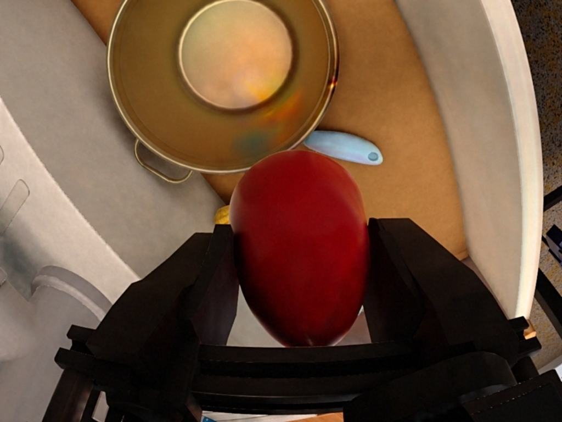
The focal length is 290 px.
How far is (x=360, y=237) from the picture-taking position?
6.3 centimetres

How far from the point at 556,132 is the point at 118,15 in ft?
3.233

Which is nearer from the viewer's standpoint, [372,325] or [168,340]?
[168,340]

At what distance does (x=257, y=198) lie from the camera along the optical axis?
7.1 cm

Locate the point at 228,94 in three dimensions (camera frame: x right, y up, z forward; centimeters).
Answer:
(-2.8, 6.1, 14.4)

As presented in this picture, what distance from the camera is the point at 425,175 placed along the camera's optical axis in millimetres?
167

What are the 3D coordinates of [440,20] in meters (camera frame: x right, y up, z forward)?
(0.063, 0.075, 0.086)

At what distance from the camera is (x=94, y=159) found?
10.0cm

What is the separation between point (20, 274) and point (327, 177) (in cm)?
15.4

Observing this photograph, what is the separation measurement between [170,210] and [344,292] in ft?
0.350

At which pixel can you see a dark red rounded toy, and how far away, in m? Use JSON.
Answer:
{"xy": [294, 195], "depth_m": 0.067}

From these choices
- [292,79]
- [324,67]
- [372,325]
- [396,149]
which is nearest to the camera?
[372,325]

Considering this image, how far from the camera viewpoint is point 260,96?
0.144m

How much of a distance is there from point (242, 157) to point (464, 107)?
4.15 inches

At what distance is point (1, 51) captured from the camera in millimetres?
62

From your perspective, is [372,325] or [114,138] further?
[114,138]

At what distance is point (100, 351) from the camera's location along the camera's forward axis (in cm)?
3.3

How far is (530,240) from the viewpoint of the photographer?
102 mm
